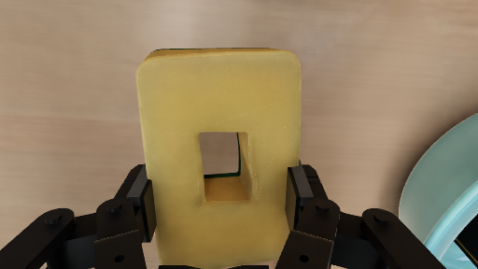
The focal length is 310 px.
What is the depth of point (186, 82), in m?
0.114
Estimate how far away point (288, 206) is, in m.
0.132
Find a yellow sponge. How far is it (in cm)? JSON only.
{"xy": [251, 233], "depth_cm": 14.5}
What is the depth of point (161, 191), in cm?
12.9
